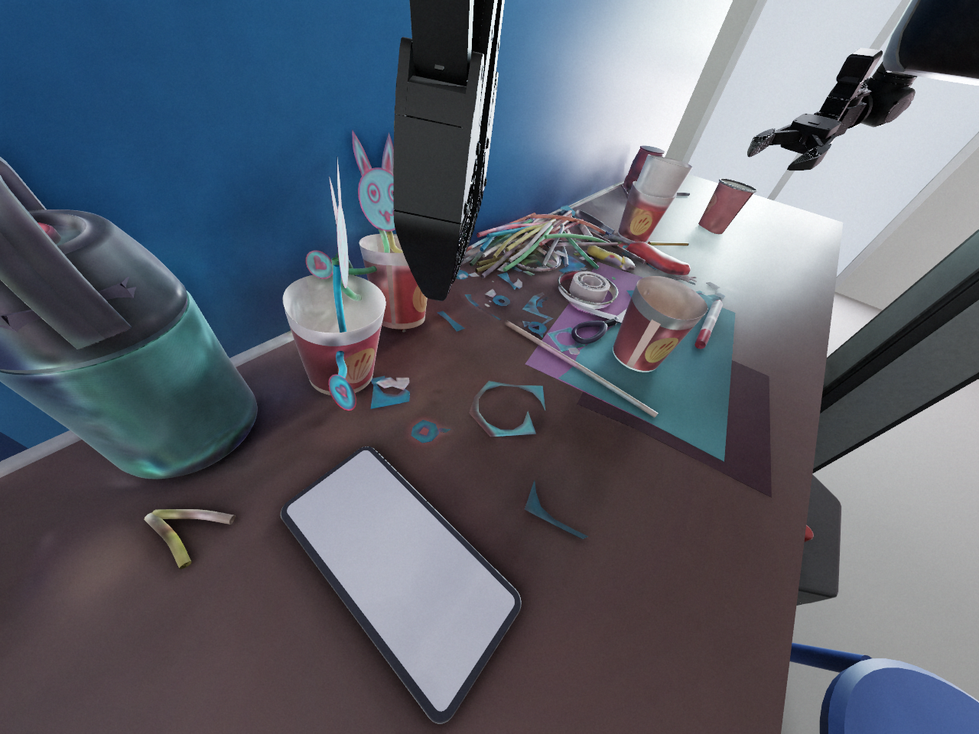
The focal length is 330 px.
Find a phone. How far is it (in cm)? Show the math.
Location: (430, 605)
Edges: (334, 467), (483, 668)
Size in pixels = sqrt((483 - 334)**2 + (668 - 467)**2) = 250 px
Real size ~ 16.0 cm
Distance from the camera = focal length * real size / size in pixels = 330 * 16.0 / 250 = 21.1 cm
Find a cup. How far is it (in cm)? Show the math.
Location: (333, 348)
Edges: (283, 303), (361, 277)
Size in pixels = sqrt((361 - 283)**2 + (303 - 277)**2) = 82 px
Real size ~ 6.5 cm
Distance from the camera = focal length * real size / size in pixels = 330 * 6.5 / 82 = 26.2 cm
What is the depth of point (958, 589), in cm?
99.1
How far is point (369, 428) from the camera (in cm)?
29.2
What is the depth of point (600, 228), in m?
0.641
